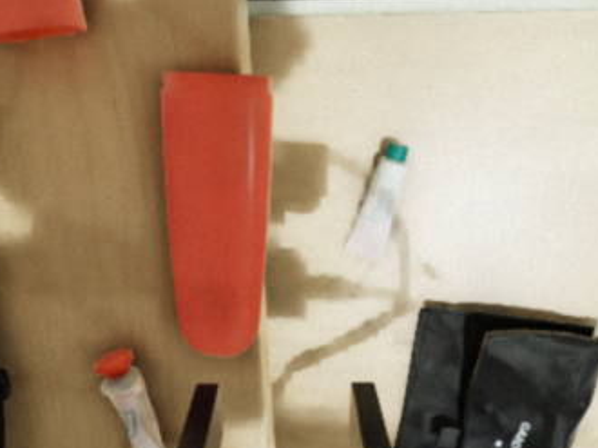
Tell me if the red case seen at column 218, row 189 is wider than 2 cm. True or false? True.
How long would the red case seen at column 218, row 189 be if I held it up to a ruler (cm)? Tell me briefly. Probably 11.7 cm.
